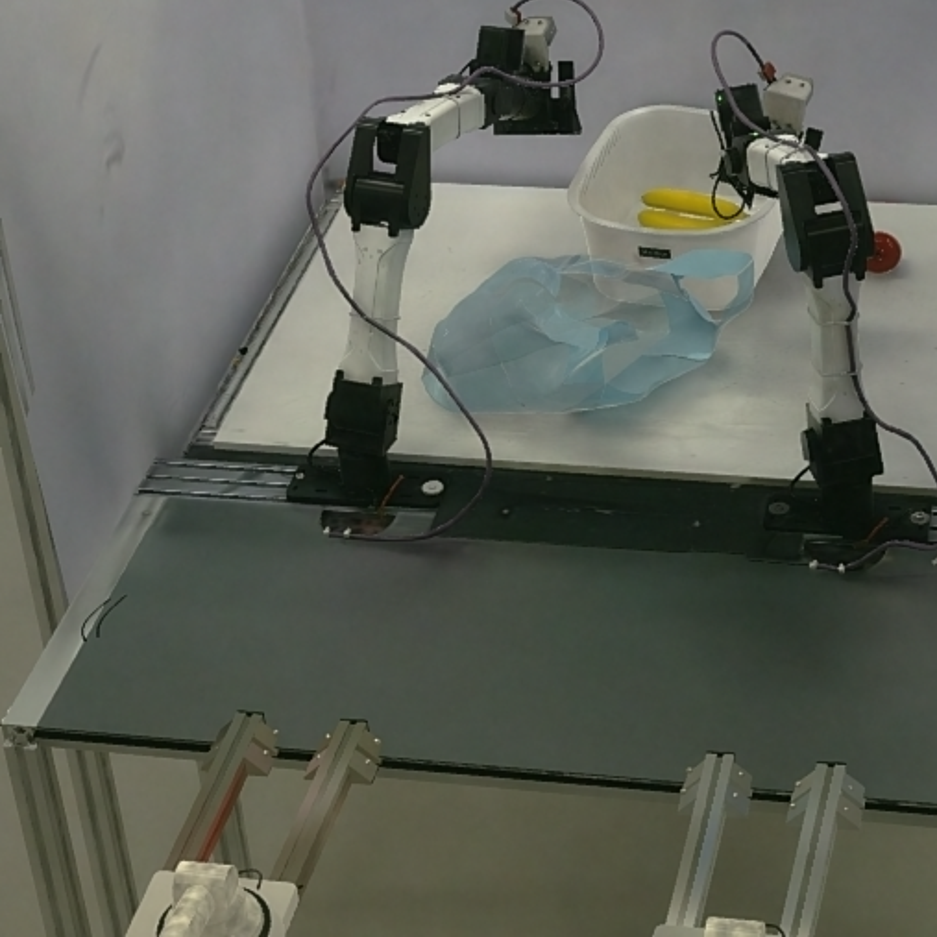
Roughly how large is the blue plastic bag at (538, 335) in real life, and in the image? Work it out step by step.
Physical span ≈ 38.2 cm
Opposite edges: (430, 340), (724, 327)
Span in the image = sqrt((724 - 430)^2 + (340 - 327)^2) = 294 px
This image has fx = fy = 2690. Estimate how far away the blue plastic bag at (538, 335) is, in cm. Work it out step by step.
Depth = focal length * physical span / span in the image = 2690 * 38.2 / 294 = 349.5 cm
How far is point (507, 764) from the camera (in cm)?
294.5
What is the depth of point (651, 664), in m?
3.072
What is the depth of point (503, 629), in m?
3.145
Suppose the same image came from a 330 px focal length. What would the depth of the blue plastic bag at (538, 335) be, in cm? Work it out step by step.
Depth = focal length * physical span / span in the image = 330 * 38.2 / 294 = 42.9 cm
